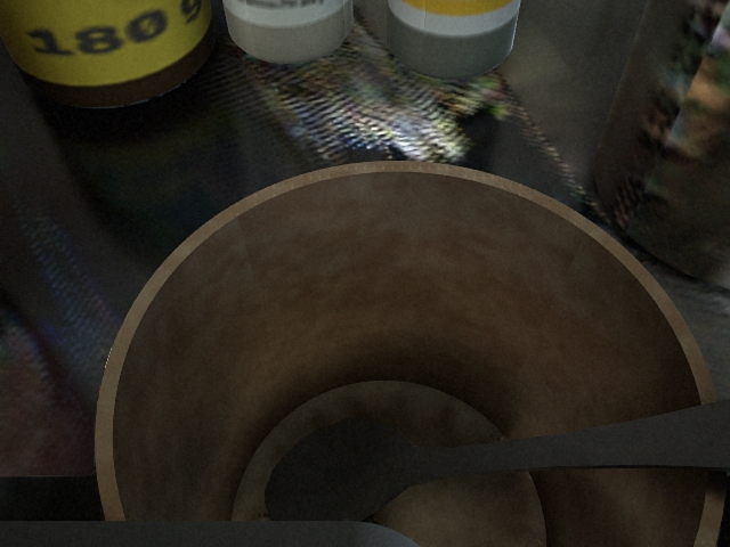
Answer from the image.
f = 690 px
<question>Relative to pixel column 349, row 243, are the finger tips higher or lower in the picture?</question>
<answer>In the picture, the finger tips appear lower than pixel column 349, row 243.</answer>
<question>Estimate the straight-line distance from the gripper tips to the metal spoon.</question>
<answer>The fingertips are 2.4 cm from the metal spoon.</answer>
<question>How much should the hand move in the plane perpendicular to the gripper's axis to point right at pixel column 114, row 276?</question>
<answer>Approximately 6.8 cm left and 3.3 cm up.</answer>
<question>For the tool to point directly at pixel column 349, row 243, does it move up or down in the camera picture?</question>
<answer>In the picture, up.</answer>
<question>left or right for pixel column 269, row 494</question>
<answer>Easy: left.</answer>
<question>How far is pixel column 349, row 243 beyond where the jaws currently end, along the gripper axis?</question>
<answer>0.8 cm from the fingertips.</answer>
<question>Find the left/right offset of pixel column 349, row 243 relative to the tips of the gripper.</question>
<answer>About 0.4 cm left.</answer>
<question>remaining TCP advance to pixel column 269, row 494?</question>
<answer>2.3 cm along the approach axis.</answer>
